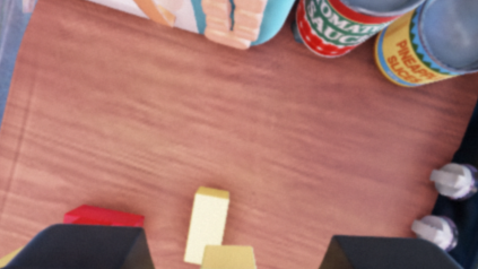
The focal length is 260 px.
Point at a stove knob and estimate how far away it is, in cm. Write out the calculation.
Pixel: (454, 185)
Edges: (445, 165), (458, 196)
Span in pixels = sqrt((458 - 445)^2 + (196 - 165)^2) = 34 px
True span: about 2.8 cm
Distance = focal length * true span / span in pixels = 260 * 2.8 / 34 = 21.4 cm
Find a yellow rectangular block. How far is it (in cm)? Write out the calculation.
Pixel: (211, 211)
Edges: (190, 223), (223, 229)
Span in pixels = sqrt((223 - 190)^2 + (229 - 223)^2) = 34 px
True span: about 2.9 cm
Distance = focal length * true span / span in pixels = 260 * 2.9 / 34 = 22.2 cm
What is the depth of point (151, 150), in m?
0.24
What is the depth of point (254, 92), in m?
0.24
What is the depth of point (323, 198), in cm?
24.4
